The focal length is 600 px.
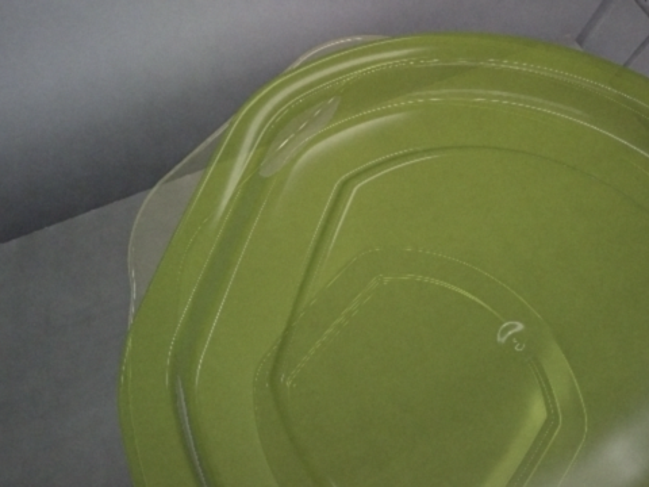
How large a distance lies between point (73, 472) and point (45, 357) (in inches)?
1.03

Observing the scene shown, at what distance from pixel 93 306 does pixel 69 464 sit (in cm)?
3.5

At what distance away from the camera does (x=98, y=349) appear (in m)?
0.14

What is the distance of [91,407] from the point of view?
0.427ft

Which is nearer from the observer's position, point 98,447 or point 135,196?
point 98,447

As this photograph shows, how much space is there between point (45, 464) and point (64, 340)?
0.03 meters

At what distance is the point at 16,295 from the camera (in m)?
0.14

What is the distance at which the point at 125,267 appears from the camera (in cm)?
14.3

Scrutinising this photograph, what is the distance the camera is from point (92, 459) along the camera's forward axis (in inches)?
4.96

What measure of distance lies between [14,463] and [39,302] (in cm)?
3.5

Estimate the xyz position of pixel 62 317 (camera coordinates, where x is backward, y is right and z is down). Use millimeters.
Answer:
(-137, -60, 17)

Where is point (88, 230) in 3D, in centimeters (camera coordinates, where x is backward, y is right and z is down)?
(-14.6, -5.8, -0.3)

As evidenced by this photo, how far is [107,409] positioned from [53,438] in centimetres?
1.2

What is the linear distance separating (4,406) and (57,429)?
0.042 feet

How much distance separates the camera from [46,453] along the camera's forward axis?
126 mm

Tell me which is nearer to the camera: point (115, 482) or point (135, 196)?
point (115, 482)

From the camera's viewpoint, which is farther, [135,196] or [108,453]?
[135,196]

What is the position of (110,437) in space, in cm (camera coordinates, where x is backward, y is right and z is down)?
(-12.8, -4.6, 4.2)

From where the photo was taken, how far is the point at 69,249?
0.14 m

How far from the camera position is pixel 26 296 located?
0.14 metres

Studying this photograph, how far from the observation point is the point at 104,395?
131 mm
